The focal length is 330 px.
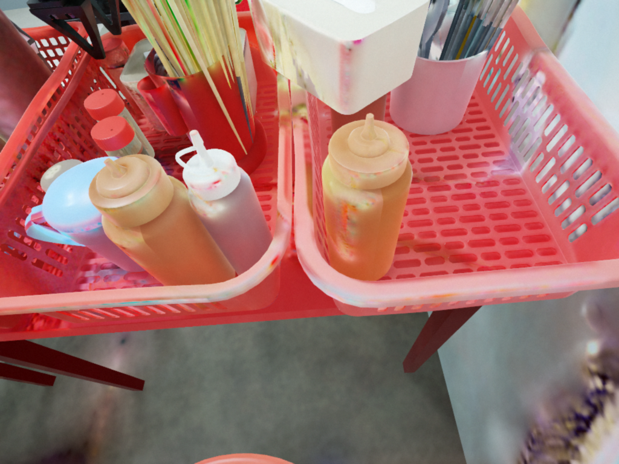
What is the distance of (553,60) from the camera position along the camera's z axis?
0.368 meters

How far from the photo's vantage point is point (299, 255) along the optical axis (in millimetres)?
271

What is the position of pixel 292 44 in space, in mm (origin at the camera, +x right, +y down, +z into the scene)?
(-18, -196, 345)

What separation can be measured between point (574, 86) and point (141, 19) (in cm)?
42.3

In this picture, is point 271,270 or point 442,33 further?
point 442,33

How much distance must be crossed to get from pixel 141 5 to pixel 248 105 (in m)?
0.159

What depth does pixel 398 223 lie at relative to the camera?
280 millimetres

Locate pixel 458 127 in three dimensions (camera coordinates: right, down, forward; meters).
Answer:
(0.211, -0.148, 0.468)

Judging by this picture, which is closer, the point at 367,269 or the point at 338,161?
the point at 338,161

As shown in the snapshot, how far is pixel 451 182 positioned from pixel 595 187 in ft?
0.457

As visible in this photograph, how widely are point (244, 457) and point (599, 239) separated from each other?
428mm

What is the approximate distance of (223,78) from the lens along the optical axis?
0.350 m

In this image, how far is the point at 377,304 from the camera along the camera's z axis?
0.248 metres

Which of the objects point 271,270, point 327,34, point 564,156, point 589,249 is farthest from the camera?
point 564,156

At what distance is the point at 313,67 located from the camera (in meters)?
0.342

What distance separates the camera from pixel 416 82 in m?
0.407

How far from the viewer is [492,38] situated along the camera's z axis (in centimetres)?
37.3
